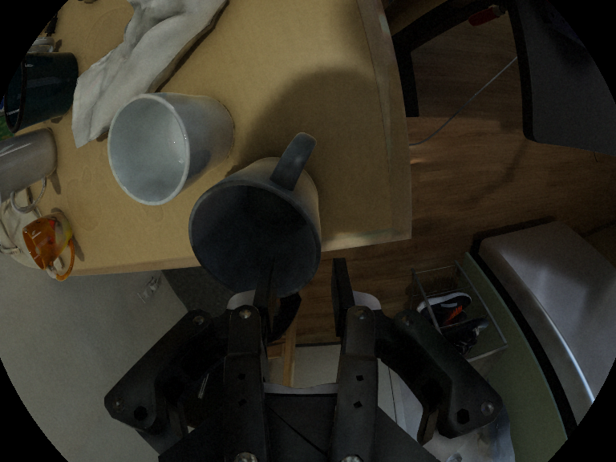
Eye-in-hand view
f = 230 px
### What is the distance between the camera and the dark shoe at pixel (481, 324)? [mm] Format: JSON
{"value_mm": 799}

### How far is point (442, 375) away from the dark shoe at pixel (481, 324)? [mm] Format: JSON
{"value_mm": 1137}

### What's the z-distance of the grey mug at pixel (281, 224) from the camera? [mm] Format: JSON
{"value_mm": 227}

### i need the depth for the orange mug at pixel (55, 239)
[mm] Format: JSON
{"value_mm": 217}

